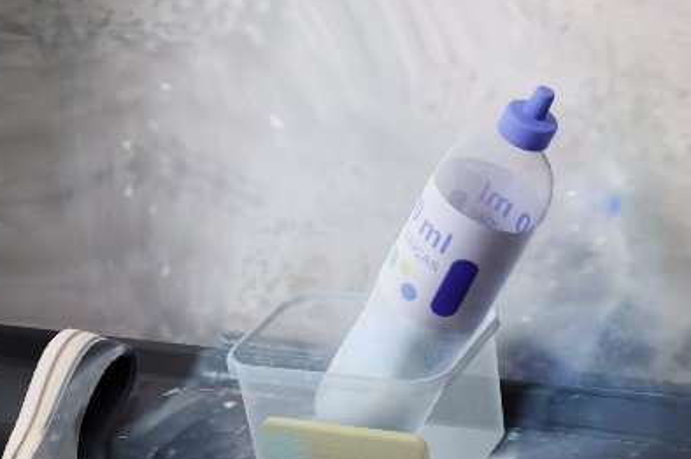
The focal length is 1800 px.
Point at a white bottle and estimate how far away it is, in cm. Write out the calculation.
Pixel: (493, 179)
Edges: (396, 241), (498, 295)
Span in the image = √((498 − 396)² + (295 − 241)²) = 115 px
Physical span ≈ 5.9 cm
Distance = focal length × physical span / span in the image = 1800 × 5.9 / 115 = 92.3 cm
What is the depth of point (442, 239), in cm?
89.4
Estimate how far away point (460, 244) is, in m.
0.890
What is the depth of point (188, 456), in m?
1.044
